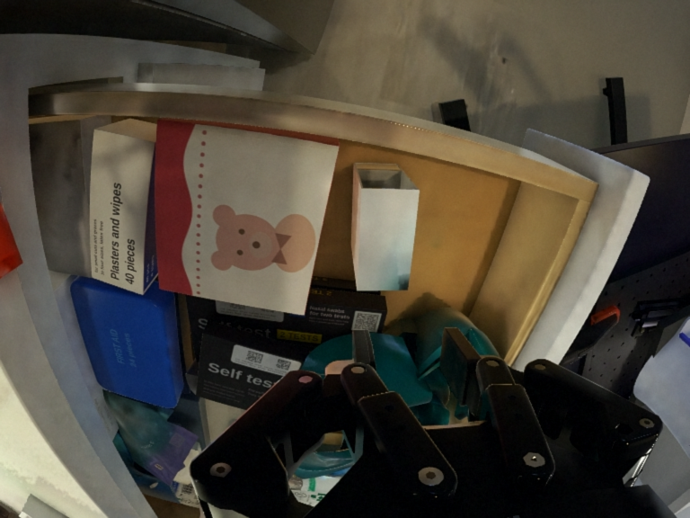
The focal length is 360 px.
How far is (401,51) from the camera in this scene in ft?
2.789

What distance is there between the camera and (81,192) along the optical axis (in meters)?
0.233

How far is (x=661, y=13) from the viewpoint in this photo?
693 mm

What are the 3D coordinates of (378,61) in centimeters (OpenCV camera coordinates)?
(9.2, -53.6, 86.4)

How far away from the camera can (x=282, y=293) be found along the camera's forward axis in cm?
25.8

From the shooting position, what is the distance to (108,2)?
17.6cm

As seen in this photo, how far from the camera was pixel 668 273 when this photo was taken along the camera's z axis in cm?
31.4

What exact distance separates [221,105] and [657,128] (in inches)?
58.81

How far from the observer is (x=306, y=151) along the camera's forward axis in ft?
0.677

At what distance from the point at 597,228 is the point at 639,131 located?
1.221m

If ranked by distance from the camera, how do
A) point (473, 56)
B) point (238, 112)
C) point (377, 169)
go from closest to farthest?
point (238, 112) < point (377, 169) < point (473, 56)

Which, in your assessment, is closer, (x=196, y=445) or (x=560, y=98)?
(x=196, y=445)

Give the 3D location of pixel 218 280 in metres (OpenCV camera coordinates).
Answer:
(-0.093, 0.015, 0.250)

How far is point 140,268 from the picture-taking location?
0.258 m

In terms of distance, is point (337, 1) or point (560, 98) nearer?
point (337, 1)

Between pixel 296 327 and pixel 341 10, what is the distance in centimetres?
87.1

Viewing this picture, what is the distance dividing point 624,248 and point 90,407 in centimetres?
59.3
